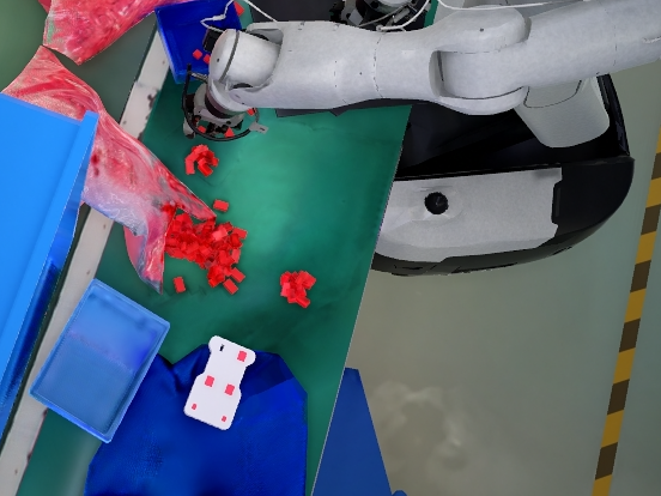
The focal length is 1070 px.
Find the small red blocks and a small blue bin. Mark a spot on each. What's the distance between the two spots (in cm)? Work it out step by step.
Small red blocks: pixel (222, 261), depth ≈ 159.3 cm
Small blue bin: pixel (123, 352), depth ≈ 154.9 cm
Difference in the image plane ≈ 19.4 cm
Depth difference = 159.3 - 154.9 = 4.4 cm
Total distance = √(difference in the image plane² + depth difference²) = √(19.4² + 4.4²) = 19.9 cm
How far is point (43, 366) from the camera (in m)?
1.462
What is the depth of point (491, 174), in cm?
218.8
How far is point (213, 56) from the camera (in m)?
1.413
